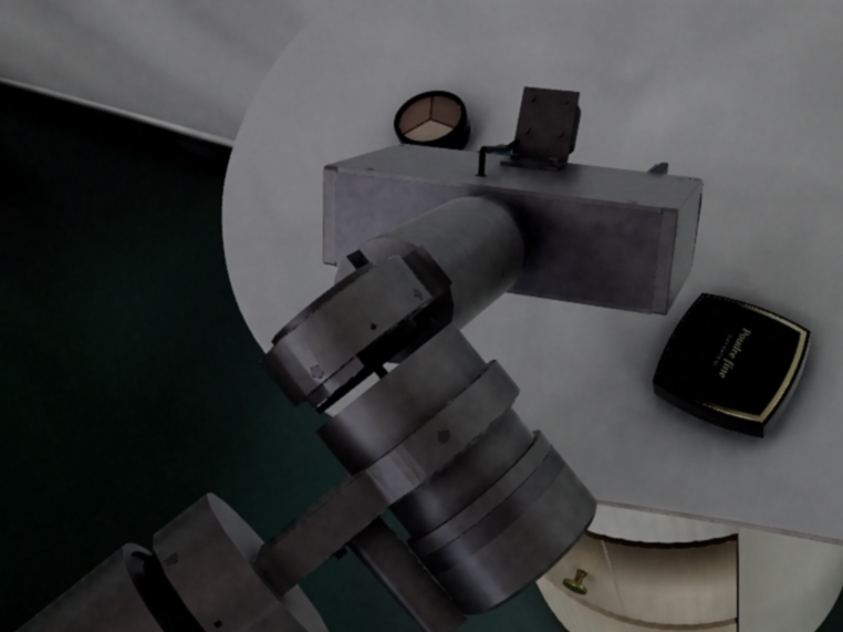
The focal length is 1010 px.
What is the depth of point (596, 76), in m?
0.69
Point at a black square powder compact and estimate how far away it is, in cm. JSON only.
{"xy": [739, 375], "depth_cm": 52.3}
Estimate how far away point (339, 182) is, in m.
0.43
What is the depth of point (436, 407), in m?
0.27
